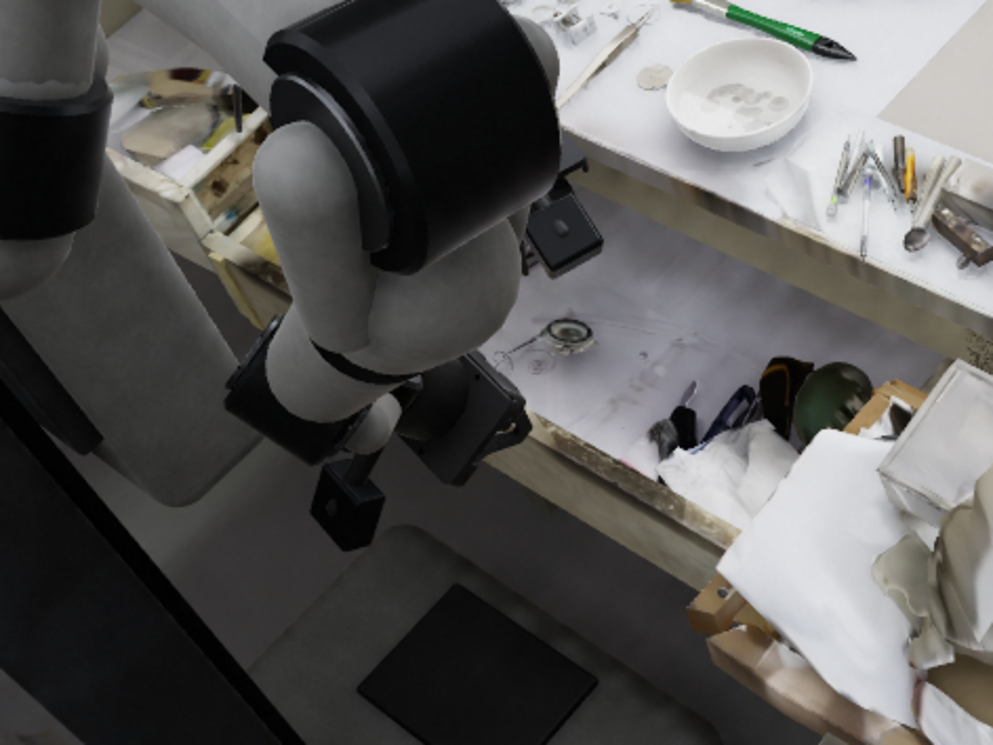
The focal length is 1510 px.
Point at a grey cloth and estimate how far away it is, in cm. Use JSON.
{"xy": [960, 596], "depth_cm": 84.2}
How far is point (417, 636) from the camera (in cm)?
152.1
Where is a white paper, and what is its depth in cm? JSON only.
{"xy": [798, 592], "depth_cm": 88.8}
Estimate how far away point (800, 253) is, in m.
1.04
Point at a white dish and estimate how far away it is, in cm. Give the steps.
Position in the image: (764, 93)
Opposite edges: (664, 94), (811, 94)
Span in pixels = 811 - 664 = 147 px
Real span ≈ 10.6 cm
Distance = focal length × real span / span in pixels = 1510 × 10.6 / 147 = 108.9 cm
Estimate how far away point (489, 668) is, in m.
1.48
